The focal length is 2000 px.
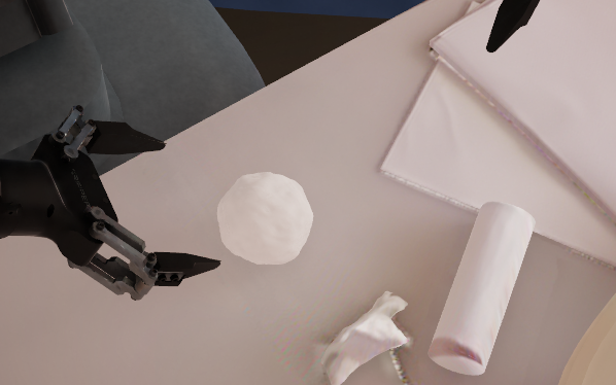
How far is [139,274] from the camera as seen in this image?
4.231 feet

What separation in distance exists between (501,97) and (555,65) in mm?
55

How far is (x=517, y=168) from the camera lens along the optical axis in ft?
4.965

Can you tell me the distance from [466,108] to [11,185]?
16.70 inches

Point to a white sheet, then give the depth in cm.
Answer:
(481,168), 151.2 cm

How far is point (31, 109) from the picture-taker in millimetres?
1657

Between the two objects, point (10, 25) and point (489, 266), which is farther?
point (10, 25)

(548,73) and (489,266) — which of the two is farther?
(548,73)

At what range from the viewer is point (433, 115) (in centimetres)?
153.7

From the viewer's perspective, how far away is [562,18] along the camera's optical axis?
5.215 feet

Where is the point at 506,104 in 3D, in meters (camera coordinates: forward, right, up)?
(1.538, 0.152, 0.068)

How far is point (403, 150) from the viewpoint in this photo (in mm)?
1517

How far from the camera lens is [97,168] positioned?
1.716 metres

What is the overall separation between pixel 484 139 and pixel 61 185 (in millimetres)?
375

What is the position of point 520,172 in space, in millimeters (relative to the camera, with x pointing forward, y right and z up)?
(1511, 161, 15)

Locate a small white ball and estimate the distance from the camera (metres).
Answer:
[268, 215], 1.409 metres

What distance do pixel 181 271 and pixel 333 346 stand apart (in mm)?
152

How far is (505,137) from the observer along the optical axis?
60.19 inches

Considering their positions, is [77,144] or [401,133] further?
[401,133]

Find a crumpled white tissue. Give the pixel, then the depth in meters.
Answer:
(373, 330), 1.412 meters

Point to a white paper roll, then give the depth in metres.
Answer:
(503, 222), 1.453 metres
